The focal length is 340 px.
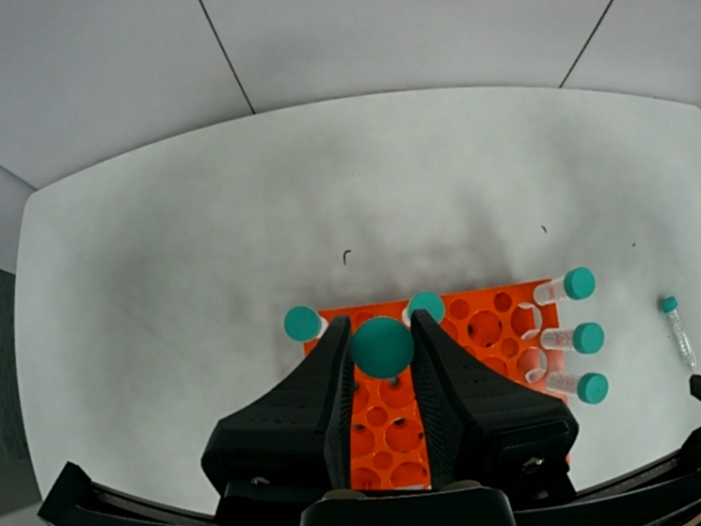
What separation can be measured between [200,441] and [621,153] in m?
0.60

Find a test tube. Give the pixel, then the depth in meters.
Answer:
(690,364), 0.254 meters

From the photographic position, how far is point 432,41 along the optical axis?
0.30 m

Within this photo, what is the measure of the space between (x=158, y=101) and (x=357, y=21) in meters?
0.24

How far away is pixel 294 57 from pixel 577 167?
34.0 centimetres

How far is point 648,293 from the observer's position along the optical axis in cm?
29.0

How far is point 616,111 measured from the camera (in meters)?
0.34

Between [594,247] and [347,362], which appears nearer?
[347,362]

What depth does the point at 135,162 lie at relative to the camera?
14.49 inches

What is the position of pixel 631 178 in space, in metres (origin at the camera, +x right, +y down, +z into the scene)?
(0.354, -0.108, 0.320)

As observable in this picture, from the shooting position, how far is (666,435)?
0.25m

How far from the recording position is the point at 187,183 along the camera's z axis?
35.4cm

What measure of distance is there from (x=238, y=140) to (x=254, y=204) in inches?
3.39

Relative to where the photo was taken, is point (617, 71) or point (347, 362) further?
point (617, 71)

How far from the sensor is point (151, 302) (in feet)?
1.08

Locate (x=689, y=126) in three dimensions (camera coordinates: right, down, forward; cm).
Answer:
(55.5, -22.8, 33.1)

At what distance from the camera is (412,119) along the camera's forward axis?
0.35m
